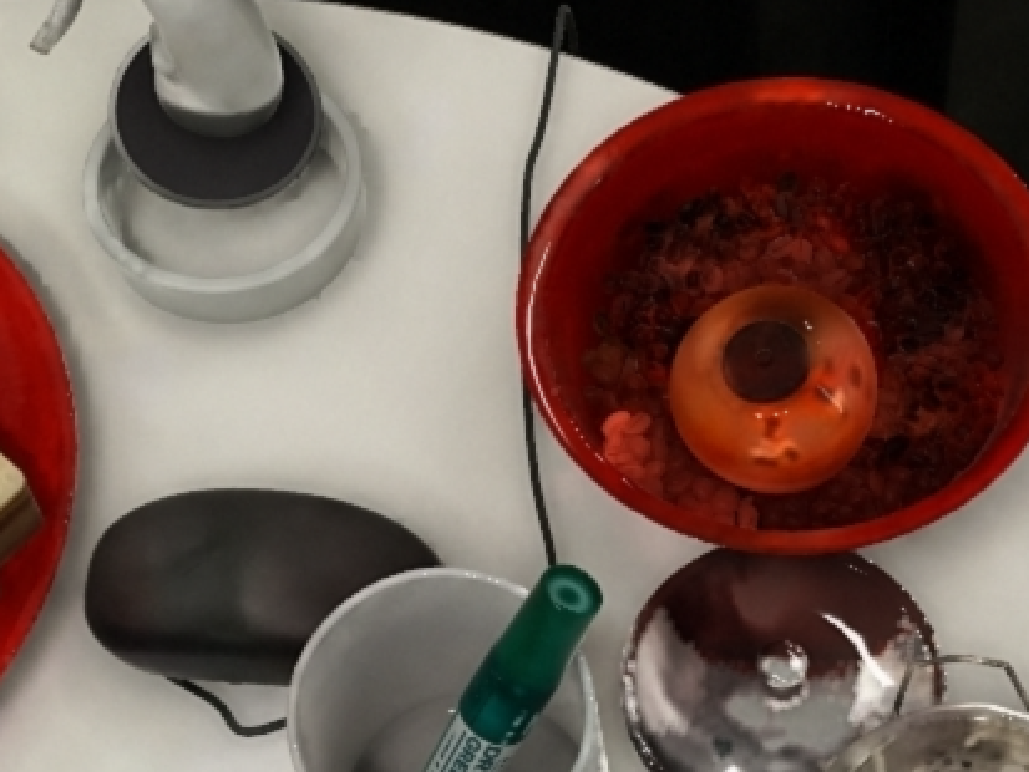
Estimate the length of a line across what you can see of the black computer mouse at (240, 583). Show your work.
Actual span ≈ 7.6 cm
Opposite edges: (149, 674), (326, 498)
Span in the image = √((326 − 149)² + (674 − 498)²) = 250 px
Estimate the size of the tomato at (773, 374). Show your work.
Actual span ≈ 6.2 cm
Opposite edges: (773, 286), (773, 493)
Span in the image = 493 − 286 = 207 px
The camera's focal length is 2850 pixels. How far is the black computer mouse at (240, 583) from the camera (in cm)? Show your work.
Depth = focal length × actual span ÷ span in the image = 2850 × 7.6 ÷ 250 = 86.6 cm
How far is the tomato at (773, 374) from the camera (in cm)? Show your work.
Depth = focal length × actual span ÷ span in the image = 2850 × 6.2 ÷ 207 = 85.4 cm
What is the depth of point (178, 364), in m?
0.932
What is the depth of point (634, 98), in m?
0.961
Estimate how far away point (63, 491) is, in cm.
88.6
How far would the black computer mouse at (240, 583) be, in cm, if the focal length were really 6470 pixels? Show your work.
Depth = focal length × actual span ÷ span in the image = 6470 × 7.6 ÷ 250 = 196.7 cm
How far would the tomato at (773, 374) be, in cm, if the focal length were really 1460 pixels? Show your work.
Depth = focal length × actual span ÷ span in the image = 1460 × 6.2 ÷ 207 = 43.7 cm
